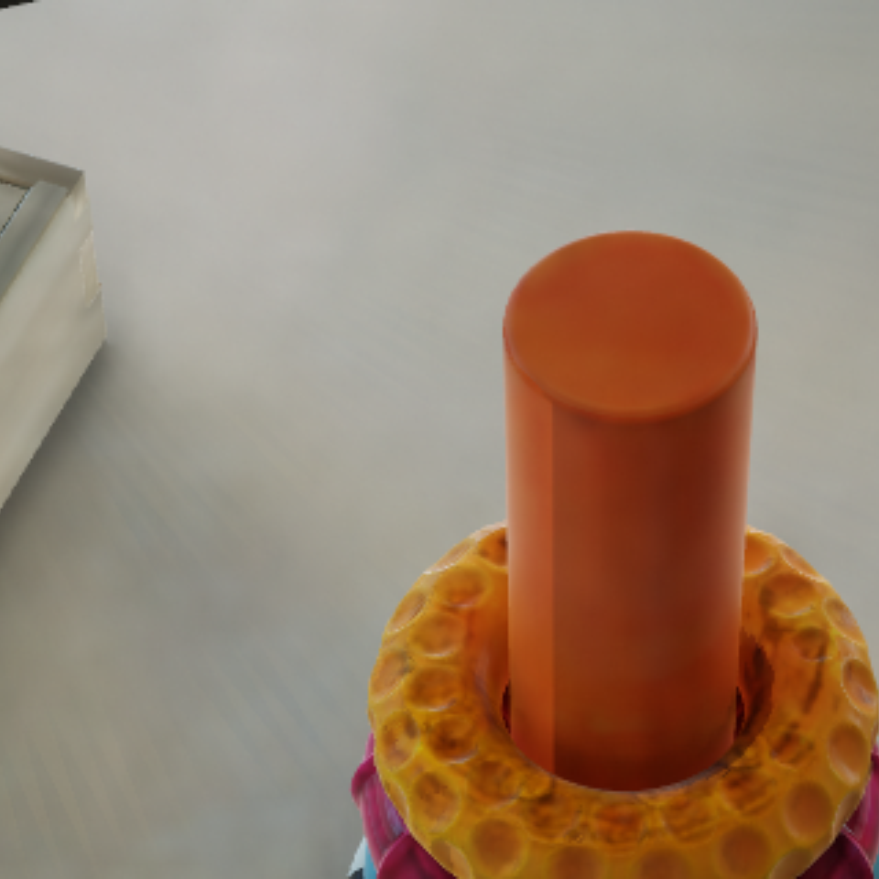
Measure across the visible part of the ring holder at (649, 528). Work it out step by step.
Real size ≈ 3.9 cm
Opposite edges: (505, 510), (746, 510)
Size in the image = 746 − 505 = 241 px
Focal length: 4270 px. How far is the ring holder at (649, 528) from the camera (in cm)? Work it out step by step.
Depth = focal length × real size / size in the image = 4270 × 3.9 / 241 = 69.1 cm
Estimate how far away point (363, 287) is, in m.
0.94
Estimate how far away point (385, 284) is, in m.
0.94
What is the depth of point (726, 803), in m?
0.72
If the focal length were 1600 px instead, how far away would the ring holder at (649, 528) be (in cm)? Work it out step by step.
Depth = focal length × real size / size in the image = 1600 × 3.9 / 241 = 25.9 cm
